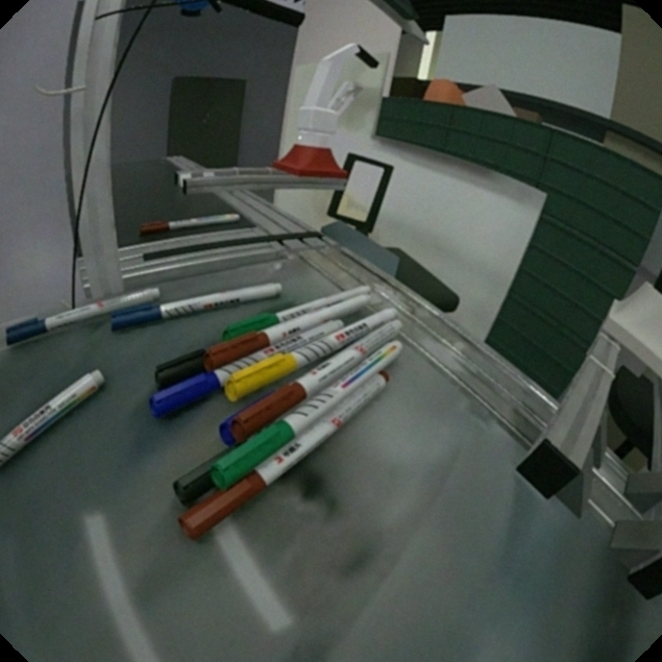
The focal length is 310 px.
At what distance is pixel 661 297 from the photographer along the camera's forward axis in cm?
21.1

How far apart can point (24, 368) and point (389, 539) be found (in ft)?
0.814

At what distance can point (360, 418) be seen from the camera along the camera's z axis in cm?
16.8

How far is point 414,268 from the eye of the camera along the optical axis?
105.2cm

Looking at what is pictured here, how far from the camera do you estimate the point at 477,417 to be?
180mm

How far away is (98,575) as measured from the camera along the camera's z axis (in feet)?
0.231

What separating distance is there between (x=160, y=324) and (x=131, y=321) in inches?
0.86

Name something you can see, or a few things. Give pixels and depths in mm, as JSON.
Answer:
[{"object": "marker", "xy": [37, 324], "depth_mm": 158}]

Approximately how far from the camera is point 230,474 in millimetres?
109

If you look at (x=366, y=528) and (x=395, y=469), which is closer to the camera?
(x=366, y=528)

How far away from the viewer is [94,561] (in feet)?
0.245

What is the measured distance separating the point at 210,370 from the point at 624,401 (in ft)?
3.693

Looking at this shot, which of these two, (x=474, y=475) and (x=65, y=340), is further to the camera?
(x=65, y=340)

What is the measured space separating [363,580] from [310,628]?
1.18 inches

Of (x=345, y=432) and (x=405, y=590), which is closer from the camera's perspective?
(x=405, y=590)

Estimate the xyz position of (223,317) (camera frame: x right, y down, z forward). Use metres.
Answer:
(-0.081, -0.010, 0.223)

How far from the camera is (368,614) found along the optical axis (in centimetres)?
8.4

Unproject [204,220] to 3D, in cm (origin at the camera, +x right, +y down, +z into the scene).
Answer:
(-16.9, -14.8, 37.3)
